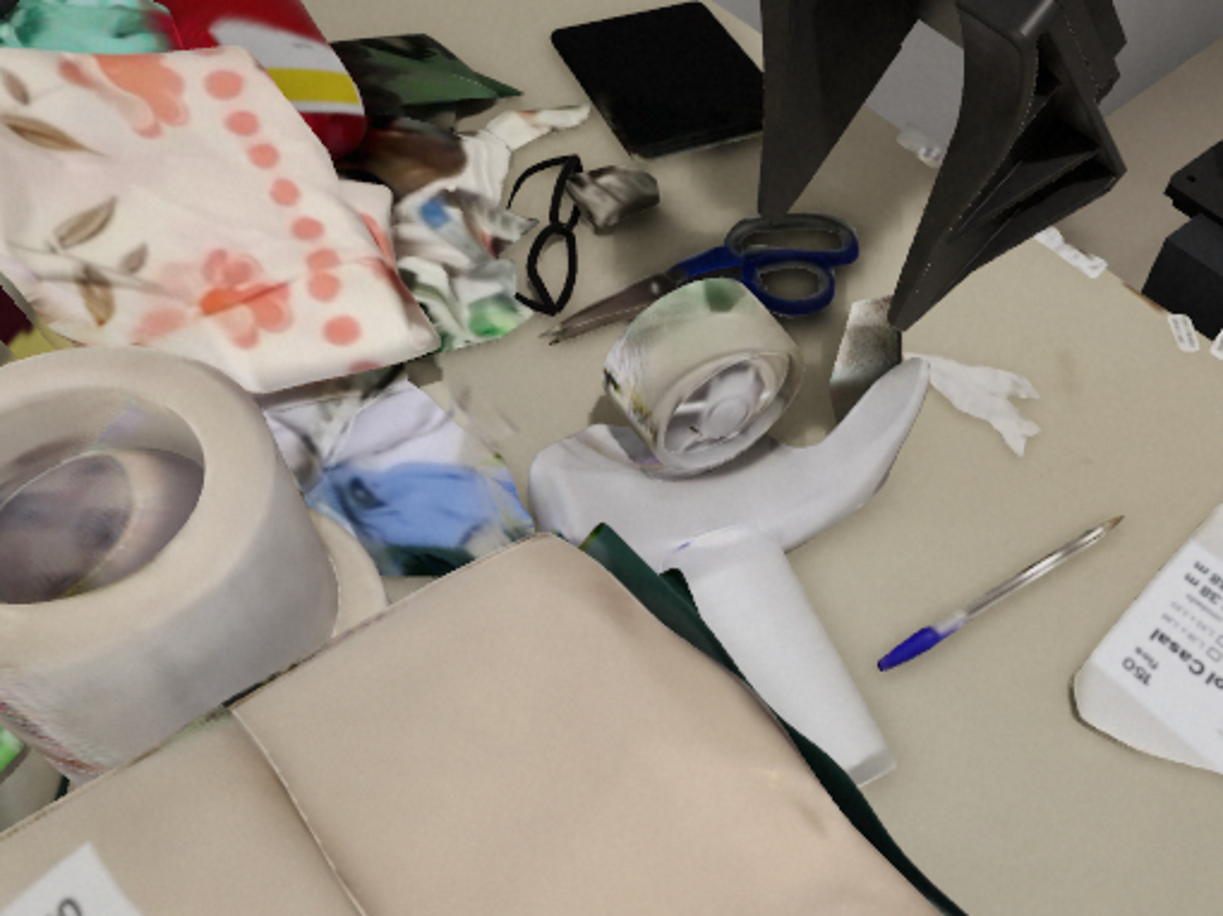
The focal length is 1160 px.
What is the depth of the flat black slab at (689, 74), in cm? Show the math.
Actual span ≈ 11.2 cm
Edges: (590, 99), (750, 59)
Span in pixels = √((750 − 590)² + (99 − 59)²) = 165 px
Depth = focal length × actual span ÷ span in pixels = 1160 × 11.2 ÷ 165 = 78.7 cm
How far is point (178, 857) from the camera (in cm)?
31.4
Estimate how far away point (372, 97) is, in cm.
70.2
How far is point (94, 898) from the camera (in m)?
0.305
